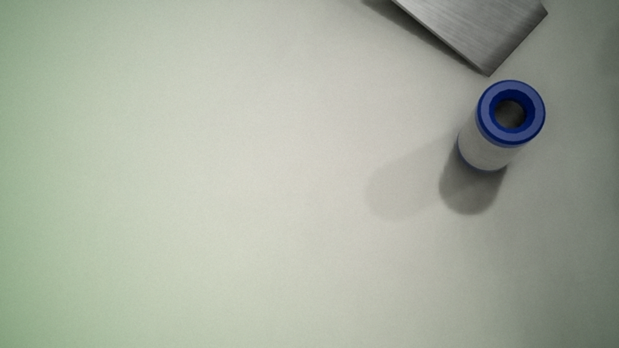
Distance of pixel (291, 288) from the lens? Approximately 33.2 cm.
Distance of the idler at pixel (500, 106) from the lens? Approximately 30.2 cm.
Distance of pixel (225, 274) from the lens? Approximately 33.4 cm.
